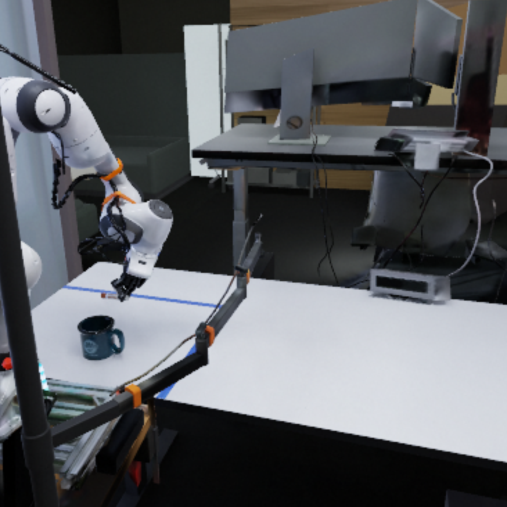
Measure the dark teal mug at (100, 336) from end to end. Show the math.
True size ≈ 12.0 cm
Opposite edges: (80, 340), (123, 333)
Size in the image = sqrt((123 - 80)^2 + (340 - 333)^2) = 44 px
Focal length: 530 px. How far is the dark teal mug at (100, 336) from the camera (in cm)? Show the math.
Depth = focal length * true size / size in the image = 530 * 12.0 / 44 = 144.5 cm
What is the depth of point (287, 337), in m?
1.593
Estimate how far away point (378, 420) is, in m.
1.234
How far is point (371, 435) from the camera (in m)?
1.187
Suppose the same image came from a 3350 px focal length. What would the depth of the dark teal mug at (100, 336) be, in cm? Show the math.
Depth = focal length * true size / size in the image = 3350 * 12.0 / 44 = 913.6 cm
